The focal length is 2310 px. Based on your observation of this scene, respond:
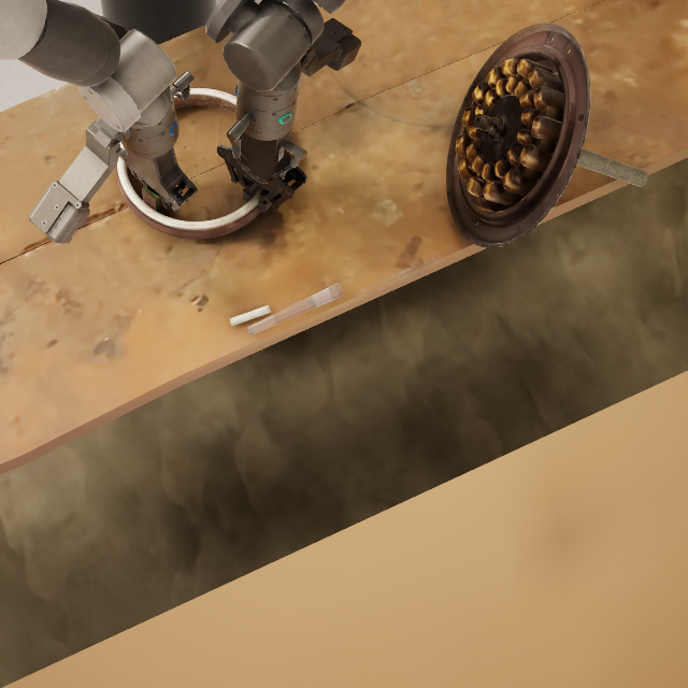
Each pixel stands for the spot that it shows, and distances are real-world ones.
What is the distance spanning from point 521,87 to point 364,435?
67.3 cm

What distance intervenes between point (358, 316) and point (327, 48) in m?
0.685

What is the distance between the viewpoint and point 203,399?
2791 mm

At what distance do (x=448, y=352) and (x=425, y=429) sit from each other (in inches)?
4.16

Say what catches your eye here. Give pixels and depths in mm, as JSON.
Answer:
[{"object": "clear plastic tube", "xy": [267, 323], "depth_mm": 2266}, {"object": "large round ring", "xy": [130, 196], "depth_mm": 2300}, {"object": "fan stator", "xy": [529, 154], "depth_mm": 2190}]

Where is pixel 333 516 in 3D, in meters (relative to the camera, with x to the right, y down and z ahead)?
(-0.012, 0.204, 2.737)

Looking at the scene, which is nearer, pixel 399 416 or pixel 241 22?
pixel 241 22

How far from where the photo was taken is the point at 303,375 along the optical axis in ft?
9.208

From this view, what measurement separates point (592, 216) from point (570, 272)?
84 mm

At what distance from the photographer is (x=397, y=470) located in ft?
9.062

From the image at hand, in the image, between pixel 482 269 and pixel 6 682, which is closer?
pixel 6 682

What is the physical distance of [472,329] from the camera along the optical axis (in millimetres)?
2836

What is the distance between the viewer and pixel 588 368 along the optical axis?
2820mm

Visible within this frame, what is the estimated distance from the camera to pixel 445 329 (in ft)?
9.302

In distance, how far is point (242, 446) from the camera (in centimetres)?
276.9

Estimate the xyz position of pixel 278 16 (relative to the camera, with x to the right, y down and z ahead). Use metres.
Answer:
(-0.058, -0.292, 2.060)

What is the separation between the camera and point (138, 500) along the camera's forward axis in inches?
107.83

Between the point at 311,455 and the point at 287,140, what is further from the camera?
the point at 311,455
